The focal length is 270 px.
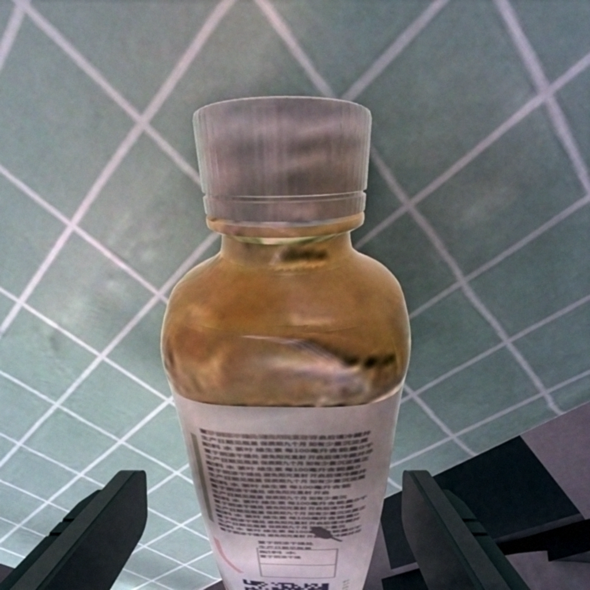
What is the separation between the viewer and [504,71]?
0.08 m

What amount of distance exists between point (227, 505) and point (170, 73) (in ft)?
0.41

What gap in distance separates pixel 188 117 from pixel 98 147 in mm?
32

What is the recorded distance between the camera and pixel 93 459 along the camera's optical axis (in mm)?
165

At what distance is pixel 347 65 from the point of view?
0.263 feet

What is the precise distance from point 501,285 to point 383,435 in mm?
82

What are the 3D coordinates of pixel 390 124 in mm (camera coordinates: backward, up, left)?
(-86, 54, -30)

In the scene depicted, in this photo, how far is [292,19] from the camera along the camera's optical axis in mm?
76

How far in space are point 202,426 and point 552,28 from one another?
0.14 metres

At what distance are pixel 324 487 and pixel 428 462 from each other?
4.61 inches

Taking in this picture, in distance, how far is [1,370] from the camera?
0.14 m

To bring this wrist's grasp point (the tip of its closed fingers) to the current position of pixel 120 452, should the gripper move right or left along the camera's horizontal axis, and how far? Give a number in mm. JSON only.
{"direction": "left", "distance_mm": 96}

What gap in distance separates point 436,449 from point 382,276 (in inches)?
5.18

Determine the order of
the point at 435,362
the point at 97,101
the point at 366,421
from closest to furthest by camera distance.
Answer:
1. the point at 366,421
2. the point at 97,101
3. the point at 435,362

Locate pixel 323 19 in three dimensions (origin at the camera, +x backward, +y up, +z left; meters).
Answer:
(-0.076, 0.076, -0.008)

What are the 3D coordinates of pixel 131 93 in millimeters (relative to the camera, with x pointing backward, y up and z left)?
(-84, 62, 50)

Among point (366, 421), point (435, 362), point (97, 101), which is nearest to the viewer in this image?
point (366, 421)

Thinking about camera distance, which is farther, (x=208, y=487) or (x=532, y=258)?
(x=532, y=258)

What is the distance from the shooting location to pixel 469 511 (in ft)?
0.25

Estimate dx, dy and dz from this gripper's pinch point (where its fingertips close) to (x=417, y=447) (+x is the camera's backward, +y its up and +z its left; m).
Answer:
(-0.054, -0.017, -0.074)

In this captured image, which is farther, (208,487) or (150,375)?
(150,375)

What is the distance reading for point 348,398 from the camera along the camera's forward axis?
5.9cm

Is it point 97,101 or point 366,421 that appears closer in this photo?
point 366,421

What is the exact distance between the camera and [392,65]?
0.263 feet

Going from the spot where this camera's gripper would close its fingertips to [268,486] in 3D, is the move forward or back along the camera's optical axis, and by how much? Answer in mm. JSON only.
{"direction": "back", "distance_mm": 25}

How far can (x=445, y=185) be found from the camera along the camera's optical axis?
94mm

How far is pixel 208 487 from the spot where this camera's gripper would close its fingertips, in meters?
0.03
